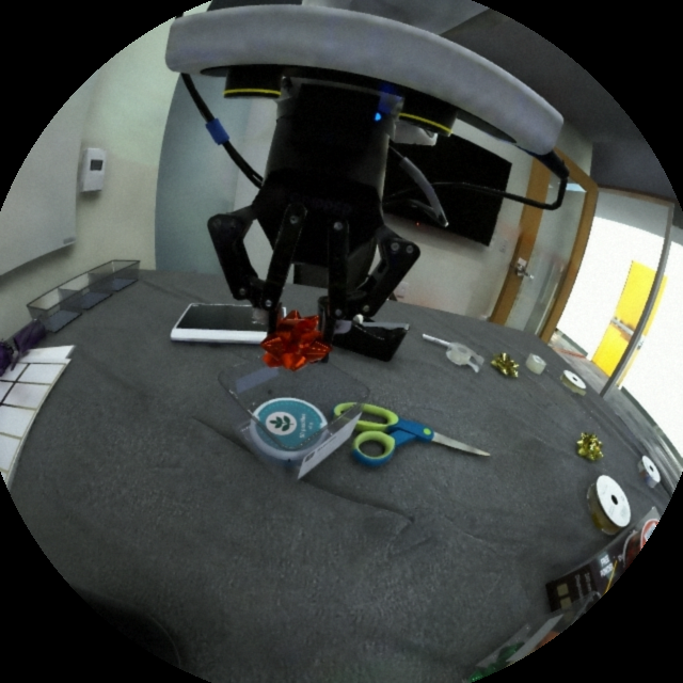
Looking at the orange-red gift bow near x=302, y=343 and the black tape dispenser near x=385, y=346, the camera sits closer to the orange-red gift bow.
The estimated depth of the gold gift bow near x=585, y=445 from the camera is 262mm.
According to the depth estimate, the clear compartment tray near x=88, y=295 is 337mm from the camera.
